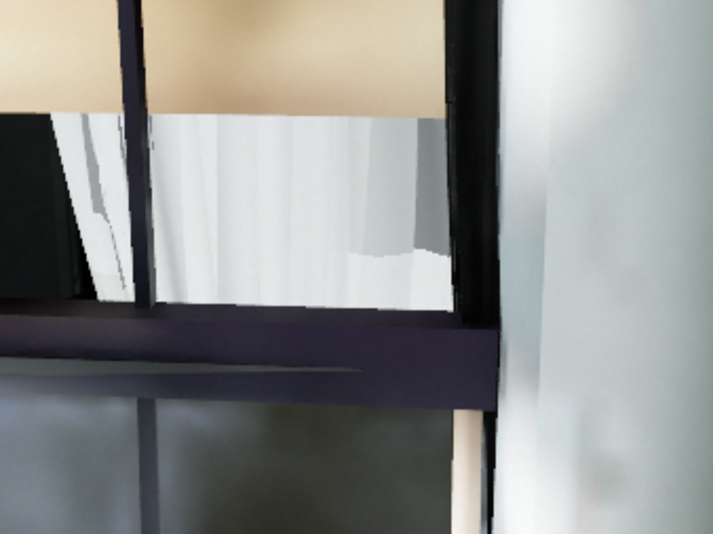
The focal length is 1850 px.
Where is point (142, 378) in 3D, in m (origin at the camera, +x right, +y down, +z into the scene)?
(-0.257, 0.134, 2.212)

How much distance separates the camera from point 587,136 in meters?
1.979

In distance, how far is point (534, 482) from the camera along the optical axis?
84.23 inches

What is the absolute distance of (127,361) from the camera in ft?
7.216

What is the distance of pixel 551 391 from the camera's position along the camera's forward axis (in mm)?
2093

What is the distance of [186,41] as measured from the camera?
2187 millimetres

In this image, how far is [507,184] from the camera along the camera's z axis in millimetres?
2082

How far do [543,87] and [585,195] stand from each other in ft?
0.411

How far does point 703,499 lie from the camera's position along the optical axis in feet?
6.968

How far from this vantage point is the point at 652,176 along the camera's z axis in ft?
6.521

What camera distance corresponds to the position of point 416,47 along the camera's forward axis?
2162 millimetres

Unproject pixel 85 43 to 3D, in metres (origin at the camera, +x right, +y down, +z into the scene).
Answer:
(-0.322, -0.265, 2.201)

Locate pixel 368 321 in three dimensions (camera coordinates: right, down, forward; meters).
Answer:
(0.013, 0.064, 2.163)
